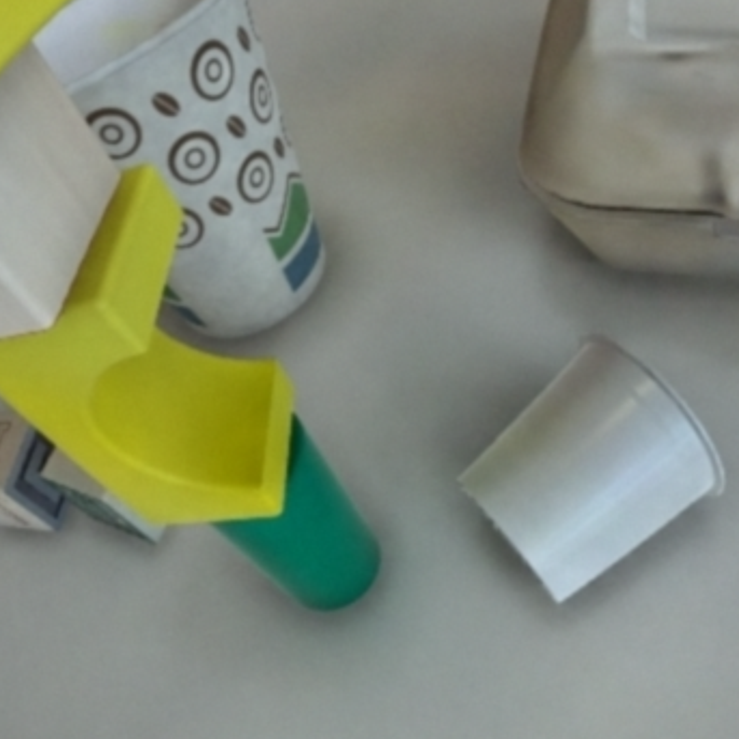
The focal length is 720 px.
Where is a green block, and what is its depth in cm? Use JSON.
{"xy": [304, 550], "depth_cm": 15.1}
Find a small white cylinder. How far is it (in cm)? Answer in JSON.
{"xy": [595, 500], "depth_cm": 13.5}
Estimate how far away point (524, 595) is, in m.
0.17
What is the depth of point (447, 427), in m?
0.20
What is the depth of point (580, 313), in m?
0.20
